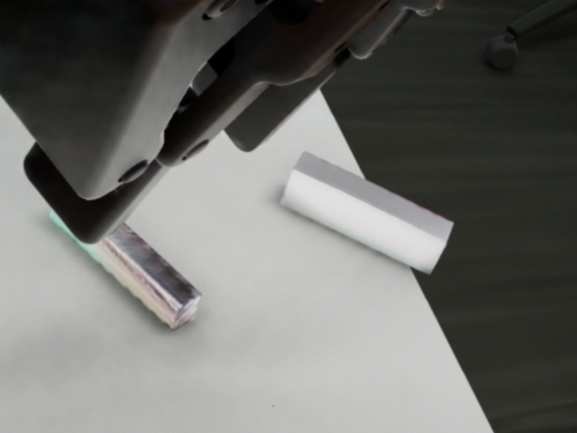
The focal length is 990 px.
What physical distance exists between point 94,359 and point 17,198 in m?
0.07

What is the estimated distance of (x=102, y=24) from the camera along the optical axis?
0.10 m

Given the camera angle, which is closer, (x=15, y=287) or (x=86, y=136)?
(x=86, y=136)

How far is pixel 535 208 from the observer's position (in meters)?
1.70

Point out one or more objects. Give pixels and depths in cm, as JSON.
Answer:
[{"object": "short bar", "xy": [403, 230], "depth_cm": 33.6}]

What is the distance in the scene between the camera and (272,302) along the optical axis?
1.025ft

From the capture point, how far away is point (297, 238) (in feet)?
1.11

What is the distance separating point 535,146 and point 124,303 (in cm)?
164.4

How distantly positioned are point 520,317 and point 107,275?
1.26 m

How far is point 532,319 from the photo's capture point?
1.49 m

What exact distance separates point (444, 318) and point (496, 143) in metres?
0.50

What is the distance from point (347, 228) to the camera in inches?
13.56

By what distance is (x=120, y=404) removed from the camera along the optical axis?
0.876 ft

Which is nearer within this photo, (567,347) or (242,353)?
(242,353)

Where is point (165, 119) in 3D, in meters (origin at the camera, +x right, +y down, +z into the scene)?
(-0.016, -0.013, 0.129)

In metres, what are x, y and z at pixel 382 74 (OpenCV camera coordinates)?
(0.179, -0.270, 1.891)

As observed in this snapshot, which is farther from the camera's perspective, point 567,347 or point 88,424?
point 567,347

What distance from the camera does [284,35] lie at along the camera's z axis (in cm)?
14.2
